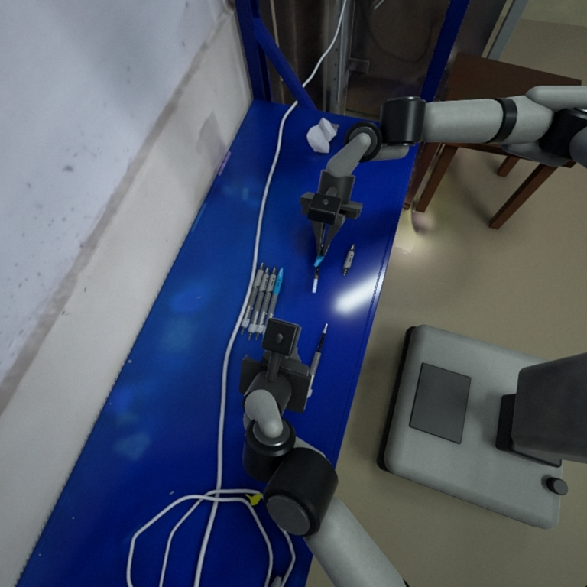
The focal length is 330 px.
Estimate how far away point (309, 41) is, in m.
1.28
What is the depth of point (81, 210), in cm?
44.9
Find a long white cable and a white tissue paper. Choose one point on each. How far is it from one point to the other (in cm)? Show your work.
Long white cable: at (261, 212), depth ≈ 68.1 cm
White tissue paper: at (314, 137), depth ≈ 70.6 cm
Offset in the image plane ≈ 19.6 cm
Depth offset = 70.6 − 68.1 = 2.5 cm
Straight-line distance = √(offset in the image plane² + depth offset²) = √(19.6² + 2.5²) = 19.8 cm
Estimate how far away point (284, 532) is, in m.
0.48
